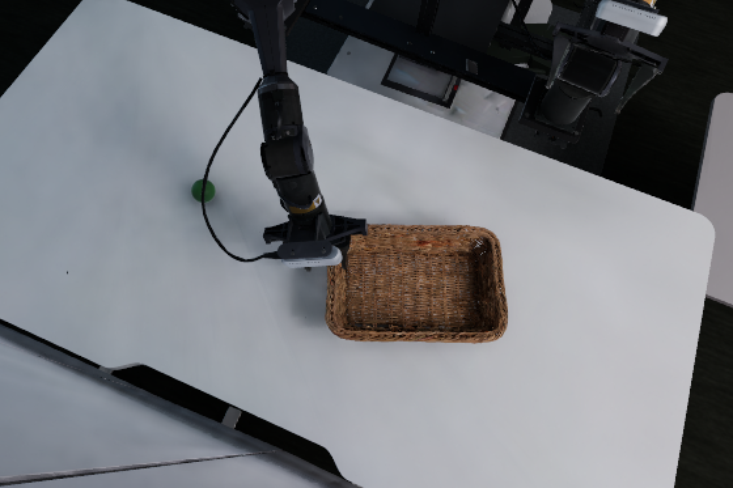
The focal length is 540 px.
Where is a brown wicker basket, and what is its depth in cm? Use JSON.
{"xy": [487, 287], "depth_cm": 93.4}
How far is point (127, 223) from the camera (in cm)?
99.4
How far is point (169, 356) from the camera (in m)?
0.904
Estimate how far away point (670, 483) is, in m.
0.860
